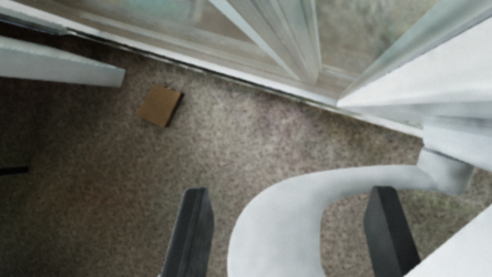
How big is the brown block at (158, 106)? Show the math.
Physical size ≈ 13.4 cm
Edge pixels: (151, 121), (168, 87)
Size in the image = √((168 − 151)² + (121 − 87)²) = 38 px
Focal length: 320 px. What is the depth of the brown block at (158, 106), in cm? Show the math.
Depth = focal length × physical size ÷ size in the image = 320 × 13.4 ÷ 38 = 112.8 cm
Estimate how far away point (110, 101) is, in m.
1.180
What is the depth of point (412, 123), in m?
0.989
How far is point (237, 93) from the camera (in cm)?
110.9
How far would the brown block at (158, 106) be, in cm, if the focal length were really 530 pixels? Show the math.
Depth = focal length × physical size ÷ size in the image = 530 × 13.4 ÷ 38 = 186.9 cm
